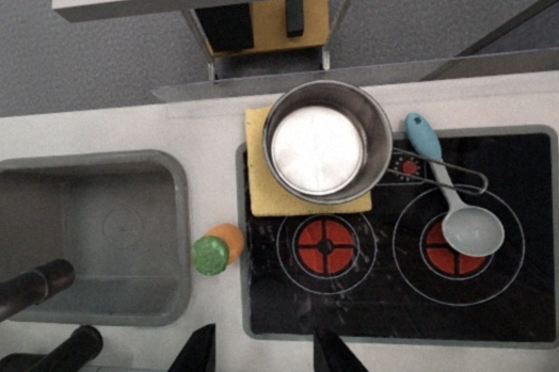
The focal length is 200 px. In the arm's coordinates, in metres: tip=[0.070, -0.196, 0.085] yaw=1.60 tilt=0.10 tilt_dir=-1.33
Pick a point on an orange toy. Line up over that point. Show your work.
Orange toy: pixel (224, 237)
Going straight down, the gripper lands at: (267, 270)
Offset right in the image ≈ -0.037 m
Offset up in the image ≈ 0.038 m
Image right, in the arm's axes = (cos(yaw), sin(yaw)) = (cos(1.60), sin(1.60)) = (-0.029, 1.000)
Image up, in the arm's axes = (-sin(yaw), cos(yaw)) = (-1.000, -0.029)
Move = offset right × image right + offset up × image up = -0.037 × (-0.029, 1.000) + 0.038 × (-1.000, -0.029) = (-0.037, -0.038) m
Target = tip + move = (0.070, -0.196) + (-0.037, -0.038) = (0.033, -0.234) m
Distance to move = √((-0.037)² + (-0.038)²) = 0.053 m
Lined up before moving (within 0.02 m)? 0.053 ≥ 0.02, so no
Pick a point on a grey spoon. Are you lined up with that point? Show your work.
Grey spoon: pixel (481, 224)
Going straight down, the gripper lands at: (267, 270)
Offset right in the image ≈ 0.181 m
Offset up in the image ≈ 0.050 m
Image right, in the arm's axes = (cos(yaw), sin(yaw)) = (cos(1.60), sin(1.60)) = (-0.029, 1.000)
Image up, in the arm's axes = (-sin(yaw), cos(yaw)) = (-1.000, -0.029)
Move = offset right × image right + offset up × image up = 0.181 × (-0.029, 1.000) + 0.050 × (-1.000, -0.029) = (-0.055, 0.180) m
Target = tip + move = (0.070, -0.196) + (-0.055, 0.180) = (0.015, -0.016) m
Distance to move = √((-0.055)² + 0.180²) = 0.188 m
Lined up (within 0.02 m)? 0.188 ≥ 0.02, so no
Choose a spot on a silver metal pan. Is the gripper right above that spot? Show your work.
Silver metal pan: pixel (306, 151)
Going straight down, the gripper lands at: (267, 270)
Offset right in the image ≈ 0.035 m
Offset up in the image ≈ 0.113 m
Image right, in the arm's axes = (cos(yaw), sin(yaw)) = (cos(1.60), sin(1.60)) = (-0.029, 1.000)
Image up, in the arm's axes = (-sin(yaw), cos(yaw)) = (-1.000, -0.029)
Move = offset right × image right + offset up × image up = 0.035 × (-0.029, 1.000) + 0.113 × (-1.000, -0.029) = (-0.114, 0.032) m
Target = tip + move = (0.070, -0.196) + (-0.114, 0.032) = (-0.044, -0.164) m
Distance to move = √((-0.114)² + 0.032²) = 0.118 m
Lined up (within 0.02 m)? 0.118 ≥ 0.02, so no
